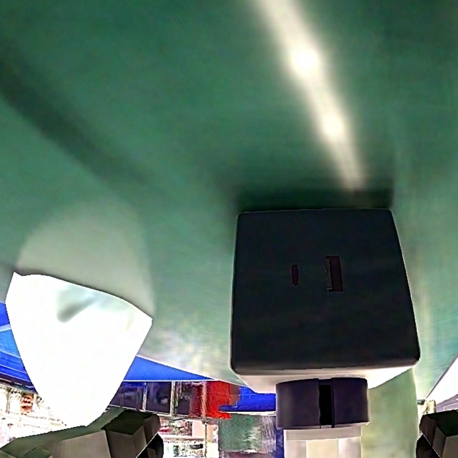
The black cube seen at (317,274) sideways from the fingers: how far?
0.8 cm to the right
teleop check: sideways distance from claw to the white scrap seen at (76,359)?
12.4 cm to the left
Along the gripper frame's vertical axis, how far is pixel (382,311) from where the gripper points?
3.7 cm up
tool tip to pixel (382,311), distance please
approximately 4.7 cm
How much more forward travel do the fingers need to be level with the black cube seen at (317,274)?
approximately 1.5 cm
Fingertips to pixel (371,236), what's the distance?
approximately 6.9 cm
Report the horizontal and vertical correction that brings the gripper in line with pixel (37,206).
10.1 cm to the left, 7.5 cm up
